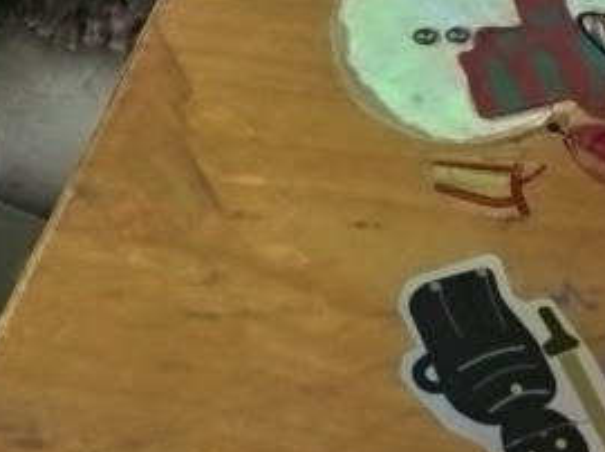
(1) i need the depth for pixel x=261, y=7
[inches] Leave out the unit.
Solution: 14.0
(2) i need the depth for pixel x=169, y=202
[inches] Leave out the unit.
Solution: 12.0
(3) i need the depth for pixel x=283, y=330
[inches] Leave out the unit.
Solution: 10.8
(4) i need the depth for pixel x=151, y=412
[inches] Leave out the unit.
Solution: 10.3
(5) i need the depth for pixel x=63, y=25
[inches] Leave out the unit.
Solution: 46.1
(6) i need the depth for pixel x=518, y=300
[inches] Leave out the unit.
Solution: 10.9
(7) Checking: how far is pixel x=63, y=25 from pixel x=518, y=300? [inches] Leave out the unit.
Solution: 38.5
